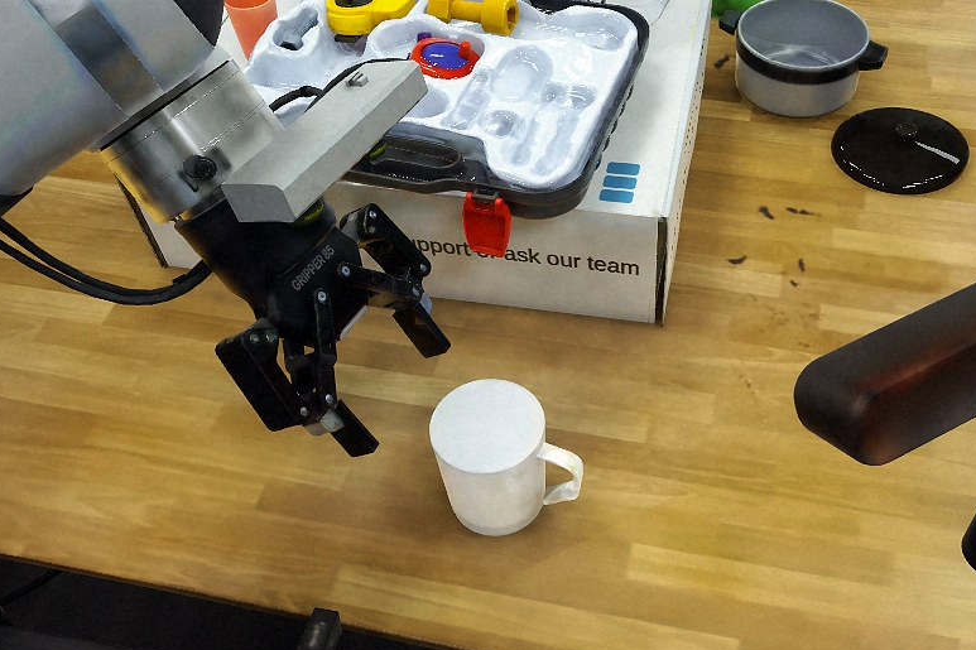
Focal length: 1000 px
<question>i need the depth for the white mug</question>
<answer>623 mm.</answer>
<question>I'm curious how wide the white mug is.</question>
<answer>75 mm.</answer>
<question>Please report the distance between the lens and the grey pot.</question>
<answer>1006 mm.</answer>
